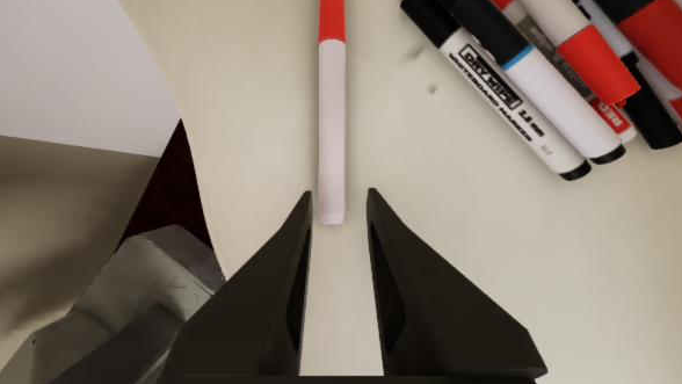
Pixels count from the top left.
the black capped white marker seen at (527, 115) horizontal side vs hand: Right.
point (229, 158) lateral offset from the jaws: 6 cm left.
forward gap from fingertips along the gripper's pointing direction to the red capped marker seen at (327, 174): 2 cm.
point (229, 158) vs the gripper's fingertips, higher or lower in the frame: Higher.
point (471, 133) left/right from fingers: 8 cm right.
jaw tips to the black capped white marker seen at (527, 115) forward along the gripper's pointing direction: 4 cm.
